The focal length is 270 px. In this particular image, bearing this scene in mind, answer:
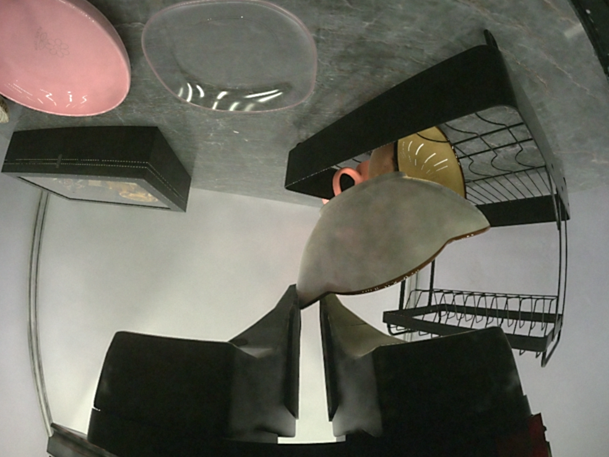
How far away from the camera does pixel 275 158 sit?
0.430 metres

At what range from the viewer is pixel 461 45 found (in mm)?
151

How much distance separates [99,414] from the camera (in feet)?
0.072

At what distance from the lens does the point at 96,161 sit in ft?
0.982

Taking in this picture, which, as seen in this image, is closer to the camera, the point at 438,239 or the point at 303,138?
the point at 438,239

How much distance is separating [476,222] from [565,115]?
0.257 metres

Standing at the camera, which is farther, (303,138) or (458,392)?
(303,138)

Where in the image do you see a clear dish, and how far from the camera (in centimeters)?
(244, 48), 18.2 centimeters

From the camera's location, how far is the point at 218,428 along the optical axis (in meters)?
0.024

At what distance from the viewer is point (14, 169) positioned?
263 millimetres

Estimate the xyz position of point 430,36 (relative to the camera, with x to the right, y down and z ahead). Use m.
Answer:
(0.092, -0.143, 0.151)

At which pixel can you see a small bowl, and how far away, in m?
(372, 222), 0.094 m

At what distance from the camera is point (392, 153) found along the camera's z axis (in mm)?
208

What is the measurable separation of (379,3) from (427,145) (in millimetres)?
183

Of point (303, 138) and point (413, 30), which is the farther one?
point (303, 138)

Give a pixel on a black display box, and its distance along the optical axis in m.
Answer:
(146, 169), 0.314 m

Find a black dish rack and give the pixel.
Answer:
(450, 80)

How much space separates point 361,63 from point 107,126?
1.163 feet

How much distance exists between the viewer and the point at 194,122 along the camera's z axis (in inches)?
12.57

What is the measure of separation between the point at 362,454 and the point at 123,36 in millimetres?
280

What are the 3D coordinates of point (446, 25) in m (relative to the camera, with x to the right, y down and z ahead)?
(0.100, -0.145, 0.136)
